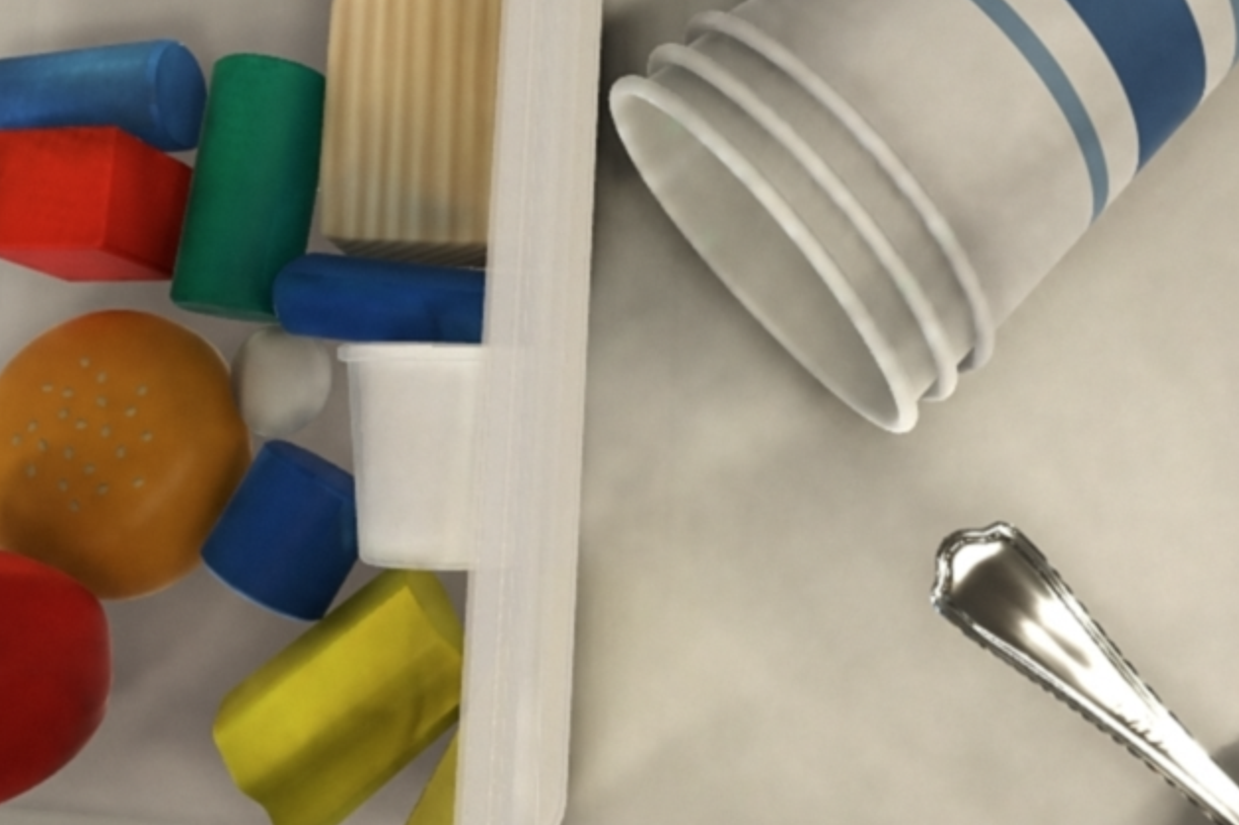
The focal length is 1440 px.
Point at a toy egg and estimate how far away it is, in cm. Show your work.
Location: (279, 397)
Edge pixels: (230, 379), (331, 379)
Size in pixels = 331 - 230 = 101 px
Actual size ≈ 2.4 cm
Depth = focal length × actual size / size in pixels = 1440 × 2.4 / 101 = 34.2 cm
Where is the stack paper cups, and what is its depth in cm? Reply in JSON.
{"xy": [1040, 14], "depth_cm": 25.5}
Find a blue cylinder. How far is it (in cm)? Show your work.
Location: (304, 533)
Edge pixels: (250, 601), (332, 464)
Size in pixels = √((332 - 250)² + (601 - 464)²) = 160 px
Actual size ≈ 3.7 cm
Depth = focal length × actual size / size in pixels = 1440 × 3.7 / 160 = 33.3 cm
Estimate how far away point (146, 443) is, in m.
0.329
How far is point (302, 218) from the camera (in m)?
0.342
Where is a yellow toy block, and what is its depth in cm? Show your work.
Location: (310, 774)
Edge pixels: (243, 791), (459, 621)
Size in pixels = √((459 - 243)² + (791 - 621)²) = 275 px
Actual size ≈ 5.7 cm
Depth = focal length × actual size / size in pixels = 1440 × 5.7 / 275 = 29.8 cm
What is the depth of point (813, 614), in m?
0.316
